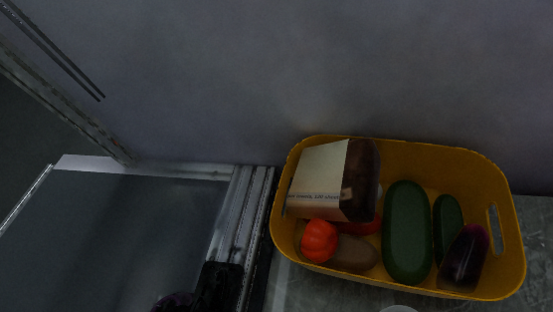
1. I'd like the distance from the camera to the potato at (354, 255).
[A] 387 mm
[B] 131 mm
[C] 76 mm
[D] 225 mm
[A]
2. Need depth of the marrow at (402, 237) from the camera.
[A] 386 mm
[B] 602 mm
[A]
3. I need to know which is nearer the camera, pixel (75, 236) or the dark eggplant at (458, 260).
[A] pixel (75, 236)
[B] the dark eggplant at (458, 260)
[B]
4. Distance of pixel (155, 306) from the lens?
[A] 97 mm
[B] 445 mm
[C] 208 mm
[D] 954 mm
[B]
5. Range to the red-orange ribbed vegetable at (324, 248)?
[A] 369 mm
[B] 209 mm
[A]
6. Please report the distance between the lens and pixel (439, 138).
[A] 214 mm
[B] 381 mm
[B]
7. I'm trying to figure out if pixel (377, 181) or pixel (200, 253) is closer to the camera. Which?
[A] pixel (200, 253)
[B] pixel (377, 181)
[B]
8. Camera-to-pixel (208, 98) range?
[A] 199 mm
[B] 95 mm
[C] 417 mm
[C]
